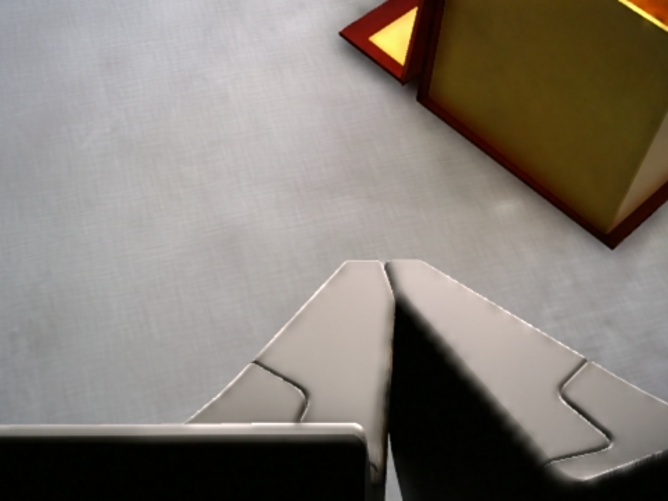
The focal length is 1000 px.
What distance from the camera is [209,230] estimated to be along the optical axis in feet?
1.198

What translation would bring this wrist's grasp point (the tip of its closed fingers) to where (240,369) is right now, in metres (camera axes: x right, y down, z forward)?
(-0.036, 0.034, 0.221)

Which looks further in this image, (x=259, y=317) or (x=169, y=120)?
(x=169, y=120)

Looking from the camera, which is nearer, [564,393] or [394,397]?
[564,393]

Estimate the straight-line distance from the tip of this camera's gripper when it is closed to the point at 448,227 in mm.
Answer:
262

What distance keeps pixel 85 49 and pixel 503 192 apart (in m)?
0.182

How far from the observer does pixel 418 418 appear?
0.296ft

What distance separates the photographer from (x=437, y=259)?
36.3cm

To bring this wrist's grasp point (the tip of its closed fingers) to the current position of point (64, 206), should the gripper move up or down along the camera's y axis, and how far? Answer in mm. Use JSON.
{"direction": "up", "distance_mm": 23}

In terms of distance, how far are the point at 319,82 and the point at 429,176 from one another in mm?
64

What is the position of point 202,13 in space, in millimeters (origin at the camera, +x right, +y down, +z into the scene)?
(-57, -102, 429)

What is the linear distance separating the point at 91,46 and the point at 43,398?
0.530ft

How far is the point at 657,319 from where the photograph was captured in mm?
353

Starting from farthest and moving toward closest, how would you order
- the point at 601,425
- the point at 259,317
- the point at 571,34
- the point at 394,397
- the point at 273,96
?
the point at 273,96
the point at 259,317
the point at 571,34
the point at 394,397
the point at 601,425

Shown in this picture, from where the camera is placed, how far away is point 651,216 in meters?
0.379

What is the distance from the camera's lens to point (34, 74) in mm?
404

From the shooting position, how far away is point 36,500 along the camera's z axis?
3.7 cm

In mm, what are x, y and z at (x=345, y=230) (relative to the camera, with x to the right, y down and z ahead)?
(4, -7, 368)

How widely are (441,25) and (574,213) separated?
8.6cm

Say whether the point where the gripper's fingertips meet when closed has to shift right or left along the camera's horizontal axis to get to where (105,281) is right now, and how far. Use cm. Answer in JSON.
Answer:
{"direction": "left", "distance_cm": 8.6}

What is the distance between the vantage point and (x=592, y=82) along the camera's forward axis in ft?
1.083

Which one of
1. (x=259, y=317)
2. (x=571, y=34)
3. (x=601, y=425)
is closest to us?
(x=601, y=425)

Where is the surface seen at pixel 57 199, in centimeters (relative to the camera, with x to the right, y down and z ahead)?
(-10.3, -1.9, 37.0)

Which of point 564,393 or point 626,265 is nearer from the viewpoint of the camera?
point 564,393

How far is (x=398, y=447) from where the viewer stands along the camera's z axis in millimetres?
99

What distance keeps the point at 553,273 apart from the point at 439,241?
43 millimetres

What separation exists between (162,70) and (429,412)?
344 millimetres
